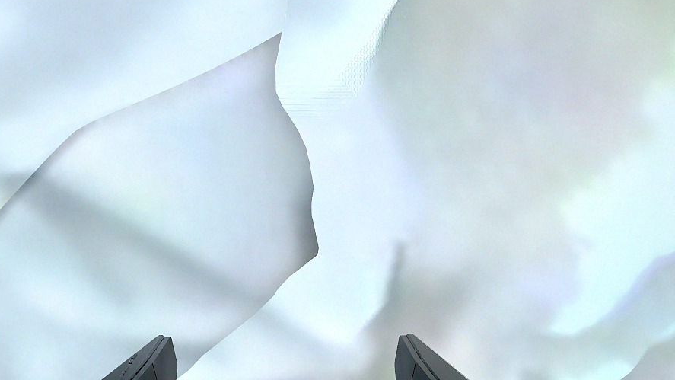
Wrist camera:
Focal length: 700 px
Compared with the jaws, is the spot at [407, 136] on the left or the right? Right.
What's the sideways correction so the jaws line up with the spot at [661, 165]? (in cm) Right: 9.9 centimetres.
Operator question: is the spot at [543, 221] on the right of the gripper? Yes.
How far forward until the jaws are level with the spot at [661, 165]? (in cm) 5.3 centimetres.
